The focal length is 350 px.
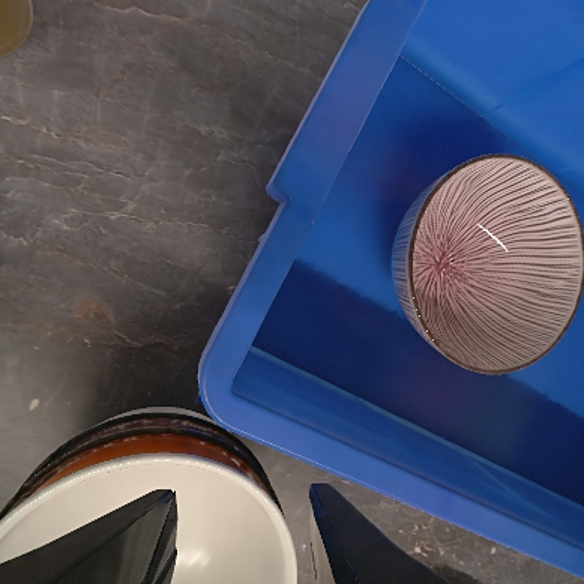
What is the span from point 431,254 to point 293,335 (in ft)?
0.33

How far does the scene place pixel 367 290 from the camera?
0.23 meters

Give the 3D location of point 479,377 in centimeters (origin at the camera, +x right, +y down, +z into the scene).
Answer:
(13.0, 5.8, 25.8)

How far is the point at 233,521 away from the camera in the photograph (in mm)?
175

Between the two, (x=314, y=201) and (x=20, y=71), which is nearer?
(x=314, y=201)

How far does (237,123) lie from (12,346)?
0.18 meters

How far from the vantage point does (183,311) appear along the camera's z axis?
0.21m

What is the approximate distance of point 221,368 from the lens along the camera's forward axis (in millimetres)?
117

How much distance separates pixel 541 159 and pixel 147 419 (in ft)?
1.00

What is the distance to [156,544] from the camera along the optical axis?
0.220 ft

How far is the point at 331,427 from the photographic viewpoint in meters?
0.14

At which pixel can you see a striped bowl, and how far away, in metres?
(512, 281), 0.229 metres

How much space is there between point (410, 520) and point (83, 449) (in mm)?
230

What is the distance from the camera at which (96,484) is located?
0.16 m

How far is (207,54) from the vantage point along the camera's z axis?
20.0cm

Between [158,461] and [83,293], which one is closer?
[158,461]

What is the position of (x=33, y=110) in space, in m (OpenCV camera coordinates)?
(-0.141, -0.099, 0.178)

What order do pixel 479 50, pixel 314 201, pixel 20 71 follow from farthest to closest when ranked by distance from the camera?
1. pixel 479 50
2. pixel 20 71
3. pixel 314 201
